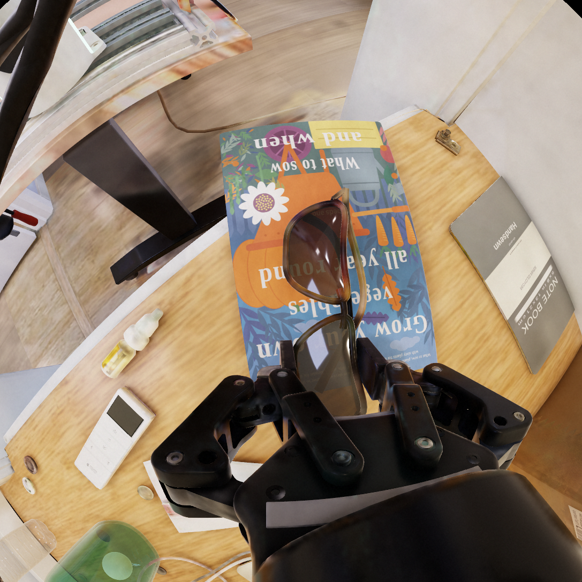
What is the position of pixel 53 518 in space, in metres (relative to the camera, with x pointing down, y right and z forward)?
(0.319, -0.341, 0.206)

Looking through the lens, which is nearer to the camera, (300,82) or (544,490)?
(544,490)

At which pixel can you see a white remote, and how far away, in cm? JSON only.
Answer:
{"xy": [129, 414], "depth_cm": 21.8}

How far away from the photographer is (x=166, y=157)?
103.7 cm

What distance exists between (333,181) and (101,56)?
0.423 meters

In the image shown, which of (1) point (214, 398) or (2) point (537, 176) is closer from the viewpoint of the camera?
(1) point (214, 398)

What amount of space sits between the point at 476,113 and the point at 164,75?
1.349ft

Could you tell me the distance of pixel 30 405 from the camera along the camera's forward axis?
0.766 feet

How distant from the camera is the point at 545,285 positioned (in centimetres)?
25.5

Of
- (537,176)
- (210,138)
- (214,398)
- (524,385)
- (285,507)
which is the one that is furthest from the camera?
(210,138)

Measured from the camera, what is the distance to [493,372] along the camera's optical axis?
24.7cm

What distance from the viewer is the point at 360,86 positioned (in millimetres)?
346

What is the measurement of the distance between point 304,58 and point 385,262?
148.8cm

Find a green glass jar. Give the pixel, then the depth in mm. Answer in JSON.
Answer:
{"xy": [101, 566], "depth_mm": 131}

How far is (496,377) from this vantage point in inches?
9.70

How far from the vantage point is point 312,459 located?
71mm

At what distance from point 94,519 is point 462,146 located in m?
0.656

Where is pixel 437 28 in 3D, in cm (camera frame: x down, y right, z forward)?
(-27.2, 15.1, 17.5)

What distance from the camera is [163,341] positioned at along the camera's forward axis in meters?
0.242
